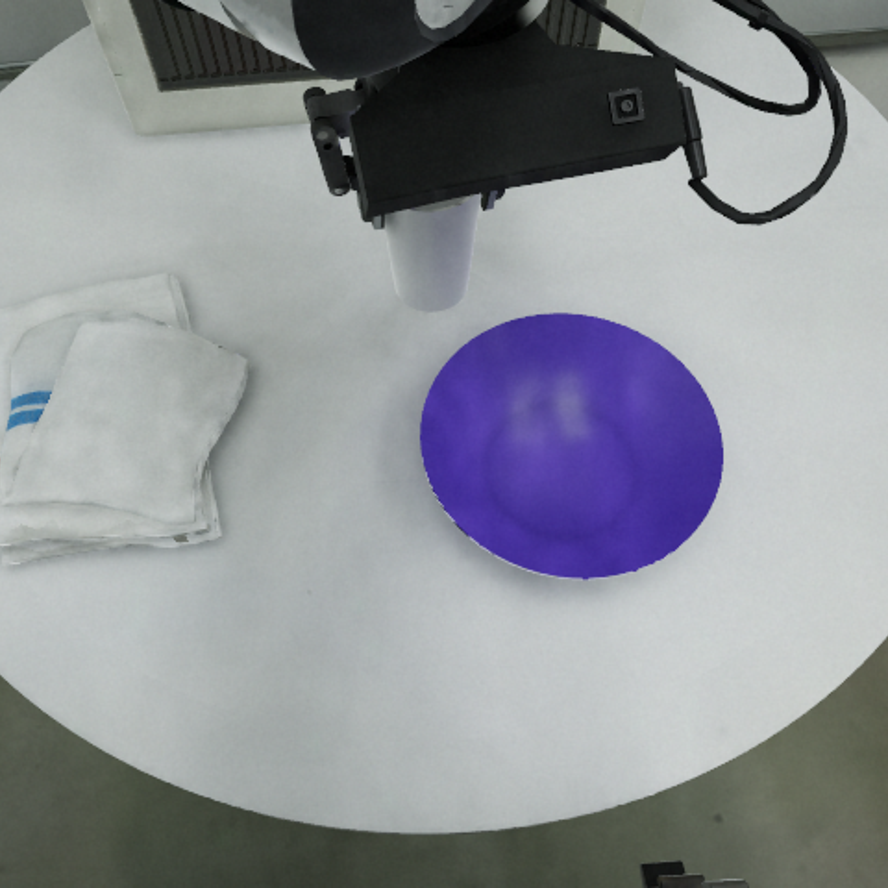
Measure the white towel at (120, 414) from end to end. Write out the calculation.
True size ~ 15.6 cm
Edges: (11, 402), (225, 426)
Size in pixels = sqrt((225 - 11)**2 + (426 - 402)**2) = 215 px
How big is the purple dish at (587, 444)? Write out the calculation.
True size ~ 20.2 cm
Edges: (420, 445), (723, 445)
Size in pixels = 723 - 420 = 303 px
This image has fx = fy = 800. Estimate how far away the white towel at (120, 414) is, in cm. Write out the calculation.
Depth = focal length * true size / size in pixels = 800 * 15.6 / 215 = 58.0 cm
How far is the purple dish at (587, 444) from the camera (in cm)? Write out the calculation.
Depth = focal length * true size / size in pixels = 800 * 20.2 / 303 = 53.3 cm
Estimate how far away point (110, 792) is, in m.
1.163
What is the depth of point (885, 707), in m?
1.211
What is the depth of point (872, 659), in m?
1.246
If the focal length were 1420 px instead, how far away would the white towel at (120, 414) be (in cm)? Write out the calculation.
Depth = focal length * true size / size in pixels = 1420 * 15.6 / 215 = 103.0 cm
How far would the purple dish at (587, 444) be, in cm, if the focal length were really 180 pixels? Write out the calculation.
Depth = focal length * true size / size in pixels = 180 * 20.2 / 303 = 12.0 cm
